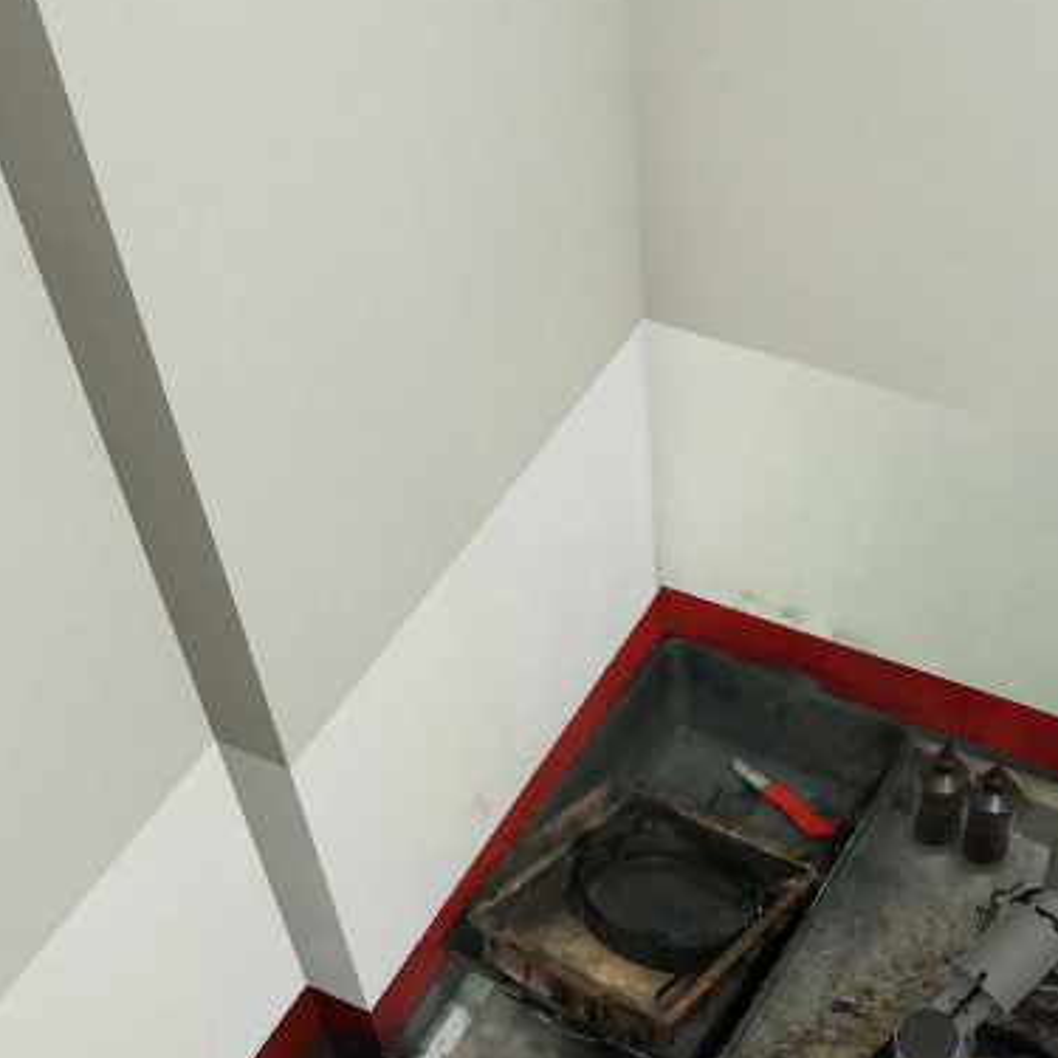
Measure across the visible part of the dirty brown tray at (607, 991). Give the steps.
Real size ≈ 26.6 cm
Opposite edges: (570, 839), (724, 989)
Apparent size = √((724 - 570)² + (989 - 839)²) = 215 px
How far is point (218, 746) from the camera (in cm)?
169.2
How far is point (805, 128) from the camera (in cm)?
173.6
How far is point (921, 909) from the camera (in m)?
2.25
